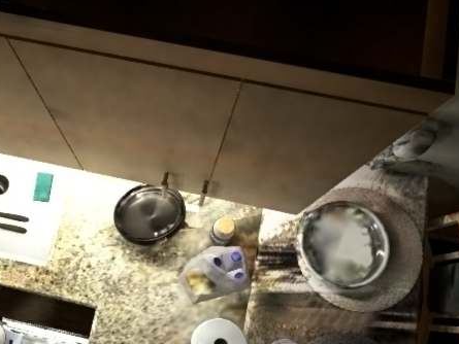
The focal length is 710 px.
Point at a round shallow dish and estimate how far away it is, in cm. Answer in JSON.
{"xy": [356, 251], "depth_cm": 218.2}
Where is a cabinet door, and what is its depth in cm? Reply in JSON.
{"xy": [128, 100], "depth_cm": 110.8}
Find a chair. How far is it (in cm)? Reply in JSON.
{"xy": [457, 290], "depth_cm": 210.4}
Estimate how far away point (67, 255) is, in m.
2.345
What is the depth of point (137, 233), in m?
2.289
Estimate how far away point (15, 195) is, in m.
2.571
